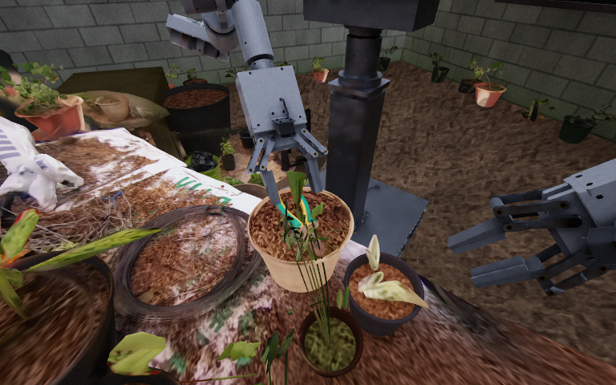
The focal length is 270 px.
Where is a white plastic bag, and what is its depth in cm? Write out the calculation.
Position in the image: (42, 176)
Edges: (2, 194), (39, 153)
Span in the image = √((39 − 2)² + (194 − 153)²) = 55 px
True span ≈ 15.8 cm
Distance = focal length × true span / span in the image = 270 × 15.8 / 55 = 77.6 cm
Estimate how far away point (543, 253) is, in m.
0.294
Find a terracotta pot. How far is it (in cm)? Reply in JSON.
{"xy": [64, 111], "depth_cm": 101.9}
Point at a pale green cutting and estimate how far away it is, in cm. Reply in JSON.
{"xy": [393, 294], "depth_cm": 43.6}
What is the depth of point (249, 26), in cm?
40.4
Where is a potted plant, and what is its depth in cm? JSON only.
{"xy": [127, 351], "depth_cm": 21.2}
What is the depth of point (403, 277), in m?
0.475
